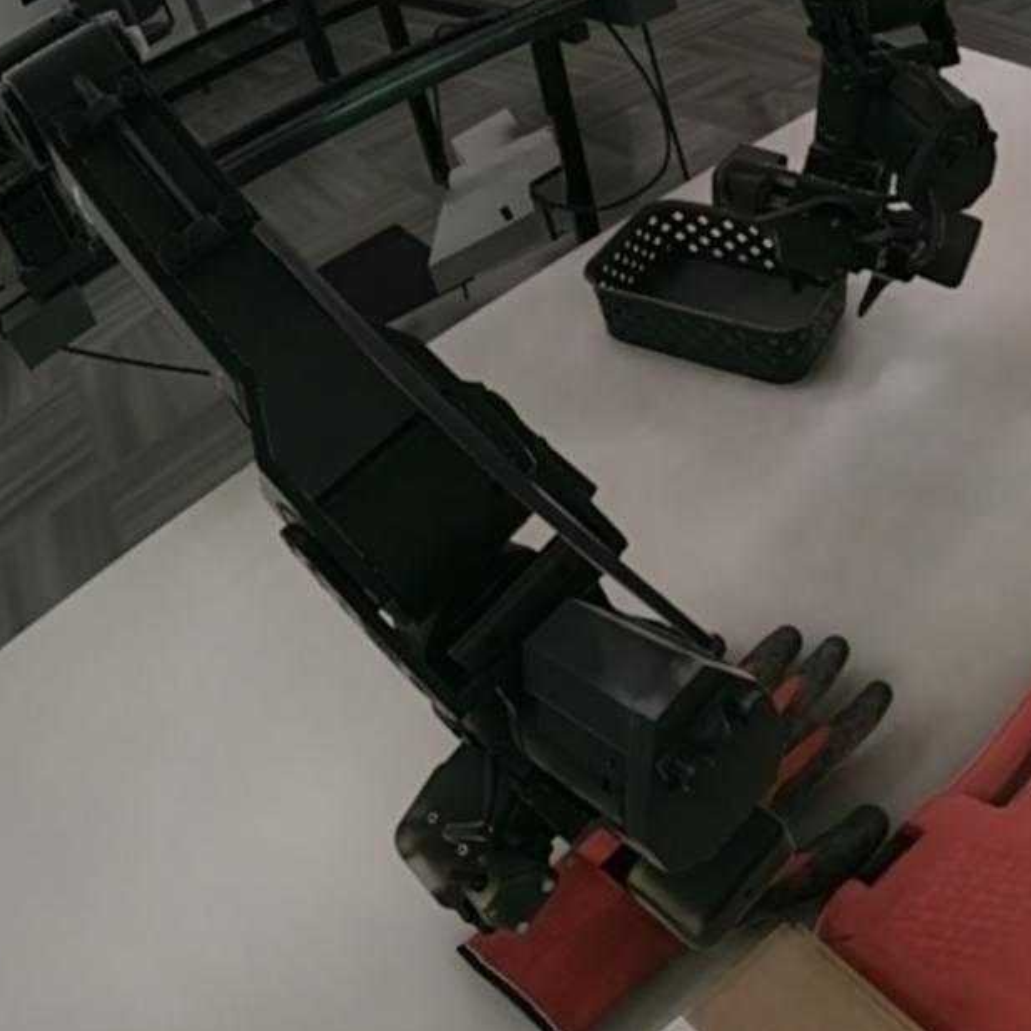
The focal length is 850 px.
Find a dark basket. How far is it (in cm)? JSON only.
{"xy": [761, 335], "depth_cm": 59.4}
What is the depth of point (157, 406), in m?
2.06
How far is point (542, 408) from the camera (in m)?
0.66
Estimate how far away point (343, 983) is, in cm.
37.8
